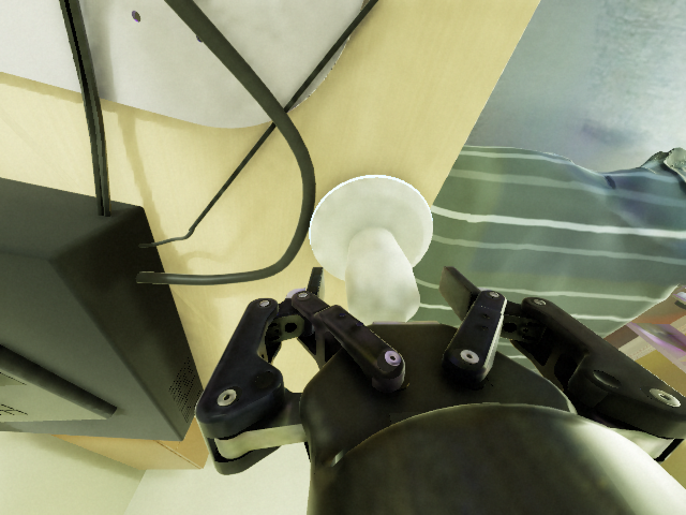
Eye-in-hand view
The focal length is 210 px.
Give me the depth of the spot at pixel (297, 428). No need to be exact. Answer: 6cm
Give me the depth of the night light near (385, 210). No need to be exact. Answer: 19cm
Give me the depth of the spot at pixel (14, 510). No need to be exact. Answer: 93cm
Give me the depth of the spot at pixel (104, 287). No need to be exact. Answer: 19cm
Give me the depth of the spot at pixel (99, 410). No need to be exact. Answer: 29cm
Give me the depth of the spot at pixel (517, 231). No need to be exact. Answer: 90cm
